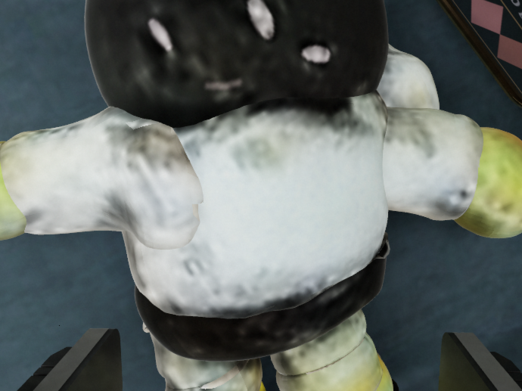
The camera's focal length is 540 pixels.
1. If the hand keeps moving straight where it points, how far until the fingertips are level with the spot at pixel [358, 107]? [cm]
0.8
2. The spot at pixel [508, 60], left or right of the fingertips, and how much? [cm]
7.5 to the right
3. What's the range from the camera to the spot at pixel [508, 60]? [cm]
18.0
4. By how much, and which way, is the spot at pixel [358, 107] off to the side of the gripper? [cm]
2.1 to the right
